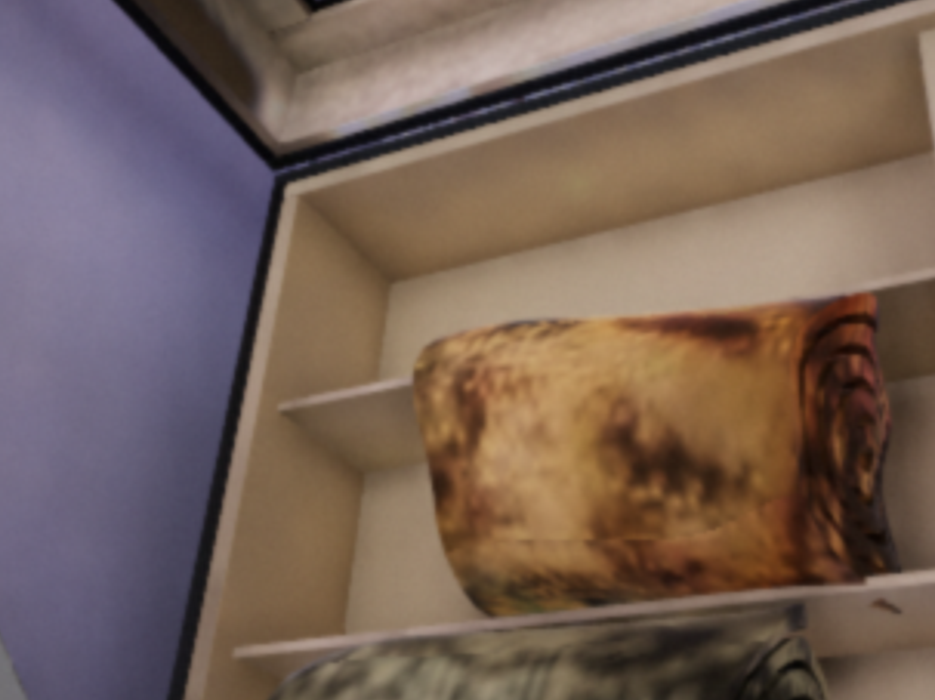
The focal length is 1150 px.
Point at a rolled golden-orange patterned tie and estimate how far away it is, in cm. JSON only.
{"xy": [640, 402], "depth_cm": 19.0}
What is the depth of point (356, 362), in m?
0.302
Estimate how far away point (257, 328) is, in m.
0.274
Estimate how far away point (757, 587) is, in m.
0.198
